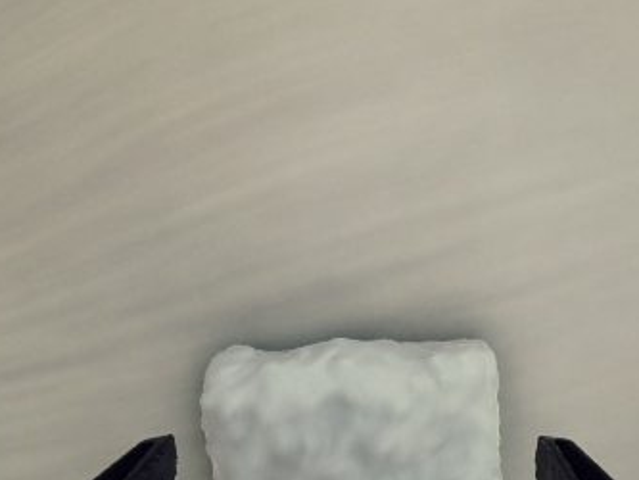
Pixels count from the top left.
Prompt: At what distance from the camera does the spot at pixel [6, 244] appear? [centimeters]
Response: About 22.5 centimeters from the camera.

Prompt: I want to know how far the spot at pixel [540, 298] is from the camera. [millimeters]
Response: Looks like 210 millimeters.

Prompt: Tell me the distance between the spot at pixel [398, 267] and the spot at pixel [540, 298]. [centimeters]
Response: The distance is about 5.5 centimeters.

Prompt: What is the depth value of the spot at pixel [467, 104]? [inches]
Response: Around 7.9 inches.

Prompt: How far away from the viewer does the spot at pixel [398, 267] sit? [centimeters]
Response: Approximately 21.3 centimeters.

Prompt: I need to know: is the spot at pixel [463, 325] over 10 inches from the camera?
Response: no

